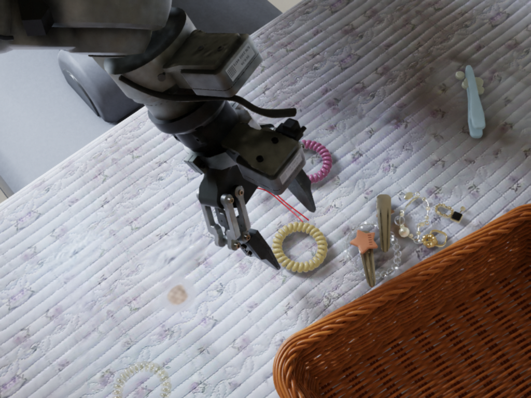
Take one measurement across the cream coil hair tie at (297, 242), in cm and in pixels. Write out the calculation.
Actual size ≈ 5.4 cm
Edge pixels: (288, 223), (311, 270)
Size in pixels = √((311 − 288)² + (270 − 223)²) = 52 px
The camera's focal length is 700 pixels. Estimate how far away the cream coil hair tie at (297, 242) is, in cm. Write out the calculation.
Depth = focal length × actual size ÷ size in pixels = 700 × 5.4 ÷ 52 = 72.7 cm
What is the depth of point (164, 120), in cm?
54.8
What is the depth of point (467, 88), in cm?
77.1
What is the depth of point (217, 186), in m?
0.586
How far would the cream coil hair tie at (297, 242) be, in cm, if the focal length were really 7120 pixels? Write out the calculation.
Depth = focal length × actual size ÷ size in pixels = 7120 × 5.4 ÷ 52 = 739.4 cm
